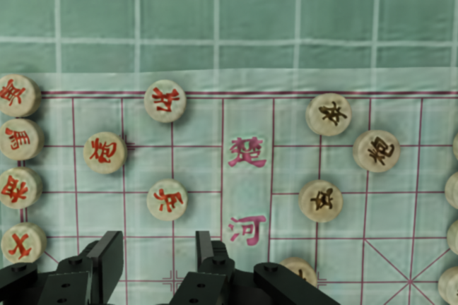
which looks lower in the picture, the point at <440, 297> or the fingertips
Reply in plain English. In the picture, the point at <440, 297> appears lower than the fingertips.
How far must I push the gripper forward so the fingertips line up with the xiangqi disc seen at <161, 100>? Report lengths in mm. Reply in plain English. The remaining forward travel before the fingers are even with the xiangqi disc seen at <161, 100> is 43 millimeters.
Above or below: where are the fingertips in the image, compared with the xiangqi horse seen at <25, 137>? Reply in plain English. In the image, the fingertips are below the xiangqi horse seen at <25, 137>.
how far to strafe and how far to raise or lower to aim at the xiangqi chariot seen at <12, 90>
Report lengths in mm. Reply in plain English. Aiming the tool tip at the xiangqi chariot seen at <12, 90> without moving forward requires 89 millimeters to the left and 81 millimeters up.
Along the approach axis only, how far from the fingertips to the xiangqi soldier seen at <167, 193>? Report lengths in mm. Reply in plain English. The axial distance from the jaws to the xiangqi soldier seen at <167, 193> is 43 millimeters.
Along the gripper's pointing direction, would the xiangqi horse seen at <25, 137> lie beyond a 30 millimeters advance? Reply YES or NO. YES
